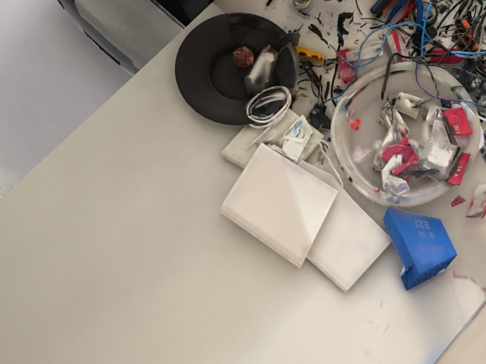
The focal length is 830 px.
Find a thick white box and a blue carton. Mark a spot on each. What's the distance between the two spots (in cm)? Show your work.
Thick white box: pixel (284, 223), depth ≈ 152.4 cm
Blue carton: pixel (414, 247), depth ≈ 151.7 cm
Gap in the image plane ≈ 24.1 cm
Depth gap = 152.4 − 151.7 = 0.7 cm
Distance = √(gap in the image plane² + depth gap²) = √(24.1² + 0.7²) = 24.1 cm
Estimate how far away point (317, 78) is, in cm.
167.5
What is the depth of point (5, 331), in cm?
148.4
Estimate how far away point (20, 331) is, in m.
1.487
